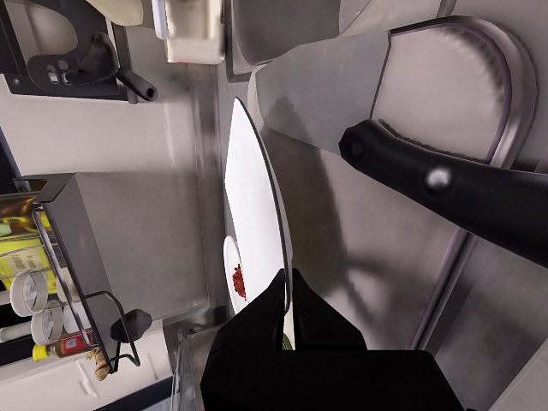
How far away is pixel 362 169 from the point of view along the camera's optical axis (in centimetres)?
11.2

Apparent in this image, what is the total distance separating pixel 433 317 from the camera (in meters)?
0.11

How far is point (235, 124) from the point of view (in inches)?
8.77

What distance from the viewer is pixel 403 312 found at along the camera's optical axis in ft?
0.38

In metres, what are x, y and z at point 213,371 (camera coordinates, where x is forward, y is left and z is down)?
(0.067, 0.017, 0.048)

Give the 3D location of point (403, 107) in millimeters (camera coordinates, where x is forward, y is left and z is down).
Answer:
(102, -61, -45)

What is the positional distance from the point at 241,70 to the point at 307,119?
0.25 meters

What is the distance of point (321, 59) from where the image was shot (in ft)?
0.48

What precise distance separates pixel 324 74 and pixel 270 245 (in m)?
0.14

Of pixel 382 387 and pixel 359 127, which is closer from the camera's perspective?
pixel 382 387

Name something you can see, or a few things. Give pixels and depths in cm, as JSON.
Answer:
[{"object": "spice rack", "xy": [80, 249], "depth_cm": 44.7}, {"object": "black handled kitchen knife", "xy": [322, 110], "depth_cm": 15.2}, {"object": "white square plate", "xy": [253, 169], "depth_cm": 23.0}]

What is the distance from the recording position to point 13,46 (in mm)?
362

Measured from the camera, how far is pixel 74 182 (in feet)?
1.53

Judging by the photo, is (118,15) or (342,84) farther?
(118,15)

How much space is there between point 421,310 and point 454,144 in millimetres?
78

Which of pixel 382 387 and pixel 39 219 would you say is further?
pixel 39 219

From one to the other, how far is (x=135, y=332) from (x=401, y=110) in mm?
635

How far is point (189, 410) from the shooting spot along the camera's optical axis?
0.56 m
